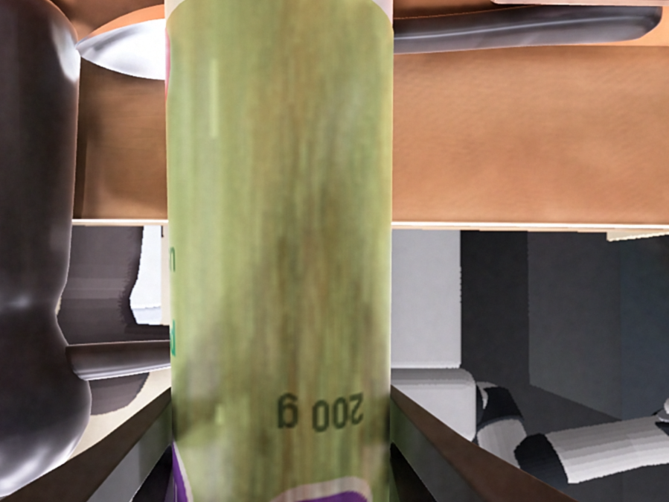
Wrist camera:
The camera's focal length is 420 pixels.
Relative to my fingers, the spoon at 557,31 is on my right.
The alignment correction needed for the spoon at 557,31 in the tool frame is 88 mm right and 92 mm up.
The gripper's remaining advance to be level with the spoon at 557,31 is 64 mm.
